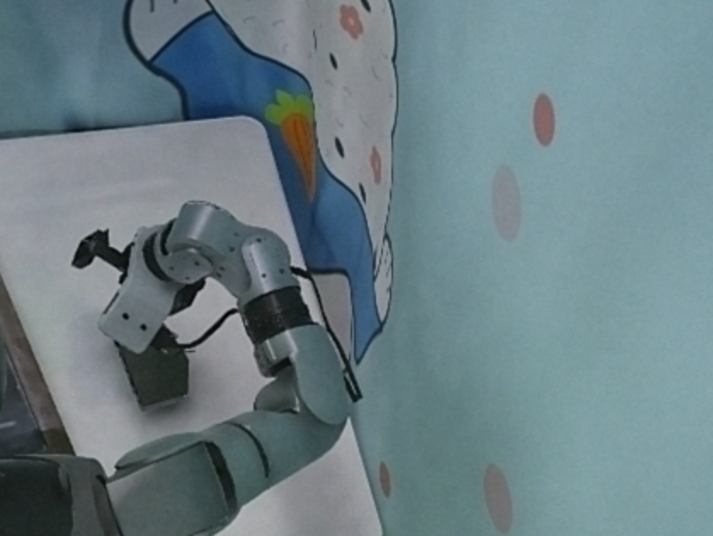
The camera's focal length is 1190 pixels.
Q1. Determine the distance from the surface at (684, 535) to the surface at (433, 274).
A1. About 399 mm.

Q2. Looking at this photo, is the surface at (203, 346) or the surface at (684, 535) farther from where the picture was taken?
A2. The surface at (203, 346).

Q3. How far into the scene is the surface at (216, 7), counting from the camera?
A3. About 1351 mm.

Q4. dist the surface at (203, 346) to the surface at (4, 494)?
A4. About 532 mm.

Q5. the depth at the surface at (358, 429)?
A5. About 1298 mm.

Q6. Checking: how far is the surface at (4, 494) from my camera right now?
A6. About 793 mm.

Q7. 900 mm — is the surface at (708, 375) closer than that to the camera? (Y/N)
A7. Y.

